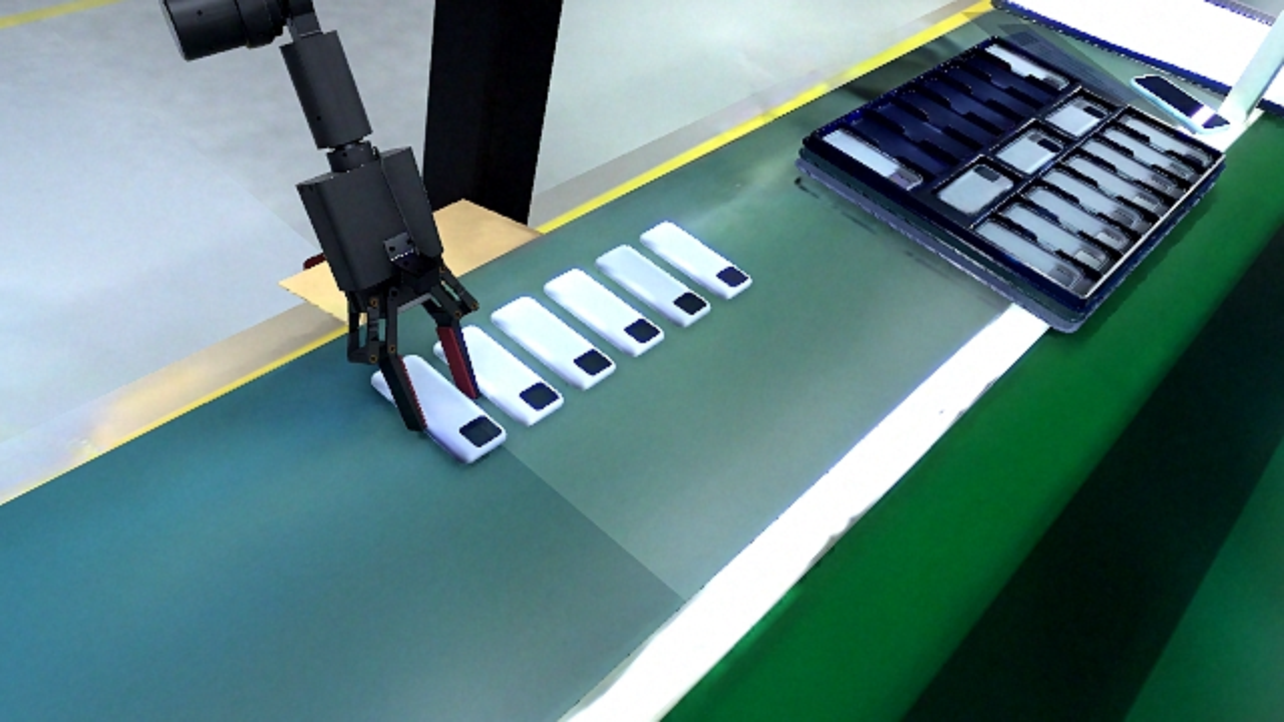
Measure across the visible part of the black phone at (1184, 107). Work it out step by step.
Physical size ≈ 16.5 cm
Edge pixels: (1137, 76), (1221, 132)
Apparent size = √((1221 − 1137)² + (132 − 76)²) = 101 px
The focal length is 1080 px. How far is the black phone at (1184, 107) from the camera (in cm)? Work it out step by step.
Depth = focal length × physical size ÷ apparent size = 1080 × 16.5 ÷ 101 = 176.4 cm
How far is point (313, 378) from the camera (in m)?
0.974
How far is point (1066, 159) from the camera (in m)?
1.488
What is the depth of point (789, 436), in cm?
104.3
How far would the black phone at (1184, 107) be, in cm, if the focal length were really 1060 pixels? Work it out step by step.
Depth = focal length × physical size ÷ apparent size = 1060 × 16.5 ÷ 101 = 173.2 cm
